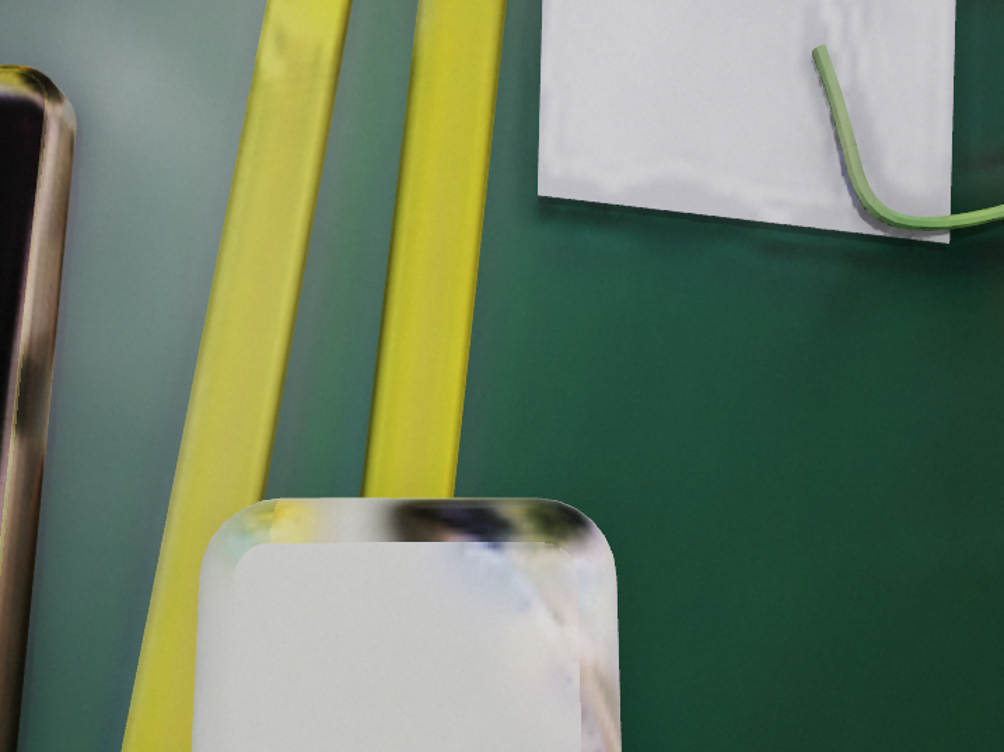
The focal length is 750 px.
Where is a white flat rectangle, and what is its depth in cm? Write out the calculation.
Pixel: (699, 18)
Edges: (540, 68), (953, 95)
Size in the image = sqrt((953 - 540)**2 + (95 - 68)**2) = 414 px
Real size ~ 10.3 cm
Depth = focal length * real size / size in the image = 750 * 10.3 / 414 = 18.7 cm
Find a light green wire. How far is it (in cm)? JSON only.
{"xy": [894, 217], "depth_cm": 17.9}
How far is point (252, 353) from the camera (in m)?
0.183
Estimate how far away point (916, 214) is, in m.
0.184
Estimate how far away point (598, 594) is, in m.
0.109
